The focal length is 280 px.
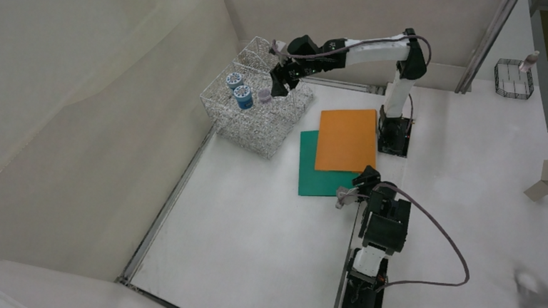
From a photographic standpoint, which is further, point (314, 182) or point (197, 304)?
point (314, 182)

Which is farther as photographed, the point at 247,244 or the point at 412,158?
the point at 412,158

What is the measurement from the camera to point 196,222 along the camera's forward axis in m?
1.122

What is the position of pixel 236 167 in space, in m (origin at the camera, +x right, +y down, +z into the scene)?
(-0.162, 0.060, 1.228)

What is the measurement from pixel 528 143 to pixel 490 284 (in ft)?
1.908

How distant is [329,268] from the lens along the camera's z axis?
0.961 metres

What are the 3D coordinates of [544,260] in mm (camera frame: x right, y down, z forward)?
(838, 330, 880)

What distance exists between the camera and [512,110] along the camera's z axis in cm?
117.7

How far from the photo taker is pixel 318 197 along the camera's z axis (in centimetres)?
110.2

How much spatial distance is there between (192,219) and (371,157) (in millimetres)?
749

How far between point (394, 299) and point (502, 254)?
377 mm

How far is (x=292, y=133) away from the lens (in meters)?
1.281

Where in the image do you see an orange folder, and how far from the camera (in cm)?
(340, 145), 118.5 cm

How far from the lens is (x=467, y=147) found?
1.119 m

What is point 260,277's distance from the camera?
977mm

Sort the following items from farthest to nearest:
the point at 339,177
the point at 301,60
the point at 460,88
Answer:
the point at 460,88
the point at 339,177
the point at 301,60

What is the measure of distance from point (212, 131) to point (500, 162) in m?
1.193

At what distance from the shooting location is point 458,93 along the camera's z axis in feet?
4.139
